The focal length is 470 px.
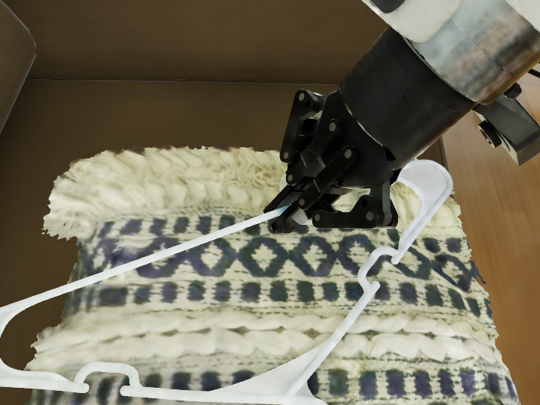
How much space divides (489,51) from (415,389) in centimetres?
23.7

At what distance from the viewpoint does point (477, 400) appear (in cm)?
35.6

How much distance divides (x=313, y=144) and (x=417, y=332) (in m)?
0.170

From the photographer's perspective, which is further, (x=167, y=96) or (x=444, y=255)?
(x=167, y=96)

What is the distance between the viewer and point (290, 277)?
1.297 ft

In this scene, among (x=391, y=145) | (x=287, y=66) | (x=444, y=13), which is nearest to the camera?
(x=444, y=13)

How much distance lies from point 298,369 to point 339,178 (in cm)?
13.8

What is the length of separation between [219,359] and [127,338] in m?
0.078

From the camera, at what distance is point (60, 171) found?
2.094ft

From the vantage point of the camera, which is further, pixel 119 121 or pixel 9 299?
pixel 119 121

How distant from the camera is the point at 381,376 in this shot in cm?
34.5

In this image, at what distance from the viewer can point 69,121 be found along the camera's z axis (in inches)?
27.39

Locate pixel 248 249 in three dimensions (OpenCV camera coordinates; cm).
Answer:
(-1.9, 4.1, 41.5)

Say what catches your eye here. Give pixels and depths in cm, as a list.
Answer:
- white coat hanger (419, 176): 41.2 cm

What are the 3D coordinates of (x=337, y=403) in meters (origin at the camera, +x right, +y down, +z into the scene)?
(0.048, 0.142, 0.335)

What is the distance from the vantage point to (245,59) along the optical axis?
0.774 meters

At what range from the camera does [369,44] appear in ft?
2.462

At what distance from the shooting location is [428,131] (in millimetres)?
293
